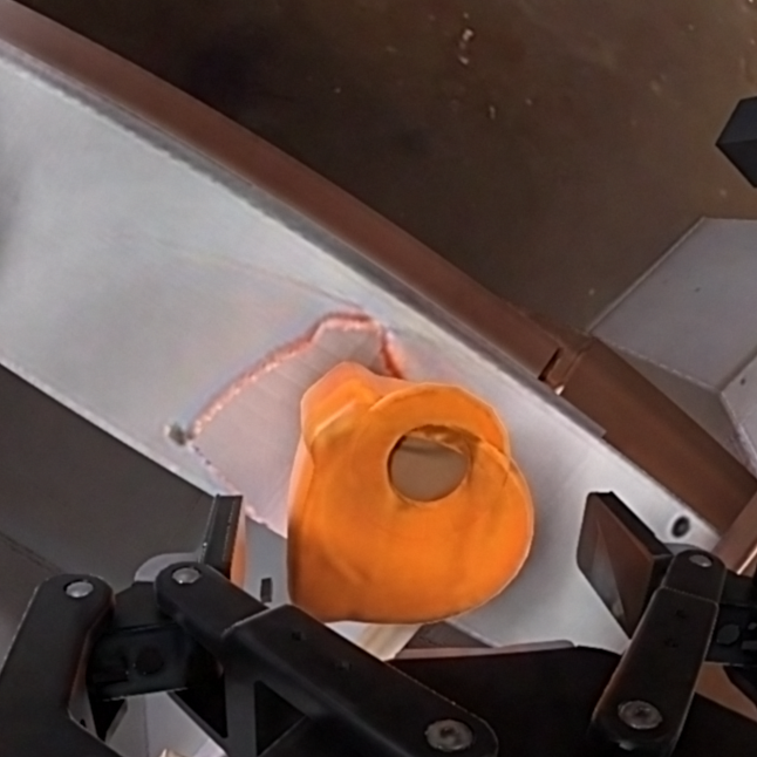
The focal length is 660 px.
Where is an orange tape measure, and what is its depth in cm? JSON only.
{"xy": [420, 475], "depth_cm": 15.2}
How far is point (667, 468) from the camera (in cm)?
21.5
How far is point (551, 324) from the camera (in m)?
0.240
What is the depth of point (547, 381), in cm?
21.9
